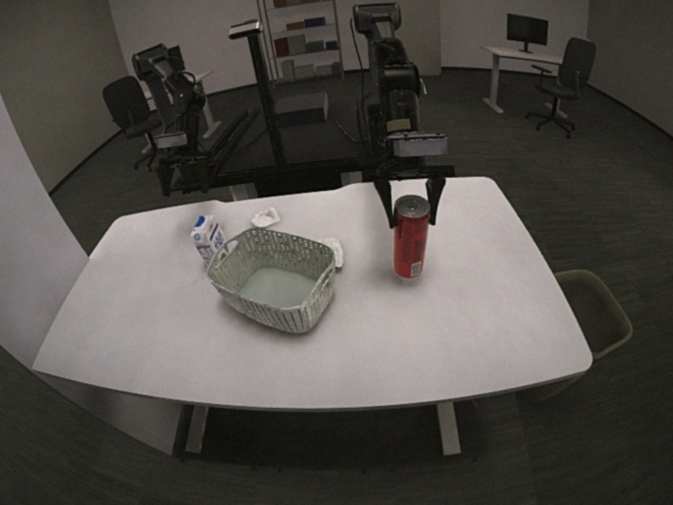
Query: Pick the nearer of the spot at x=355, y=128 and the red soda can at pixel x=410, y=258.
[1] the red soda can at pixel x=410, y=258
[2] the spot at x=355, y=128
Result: 1
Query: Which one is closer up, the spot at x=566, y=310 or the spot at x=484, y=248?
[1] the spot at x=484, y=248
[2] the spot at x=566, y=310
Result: 2
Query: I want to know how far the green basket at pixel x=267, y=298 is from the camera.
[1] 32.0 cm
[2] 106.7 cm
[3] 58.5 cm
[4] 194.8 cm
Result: 3
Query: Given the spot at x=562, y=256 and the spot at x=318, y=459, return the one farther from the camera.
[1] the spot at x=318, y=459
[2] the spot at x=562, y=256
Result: 2
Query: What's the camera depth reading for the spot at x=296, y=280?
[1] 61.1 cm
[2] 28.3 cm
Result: 1
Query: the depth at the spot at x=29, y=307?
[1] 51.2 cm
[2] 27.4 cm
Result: 1
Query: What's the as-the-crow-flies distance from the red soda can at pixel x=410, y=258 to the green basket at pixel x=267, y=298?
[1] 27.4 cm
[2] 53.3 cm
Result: 1
